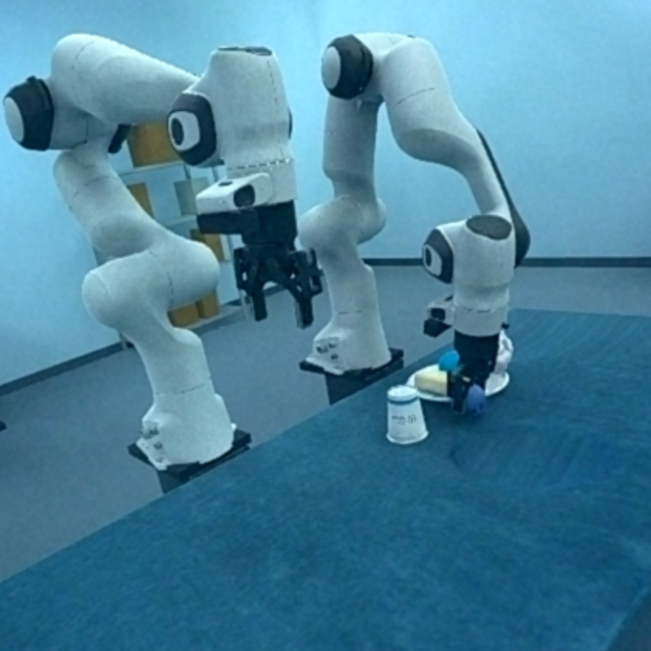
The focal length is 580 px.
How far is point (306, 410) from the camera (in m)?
3.04
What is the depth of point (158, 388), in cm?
104.5
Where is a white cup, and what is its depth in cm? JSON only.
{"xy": [407, 418], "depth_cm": 101.3}
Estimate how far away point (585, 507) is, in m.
0.78
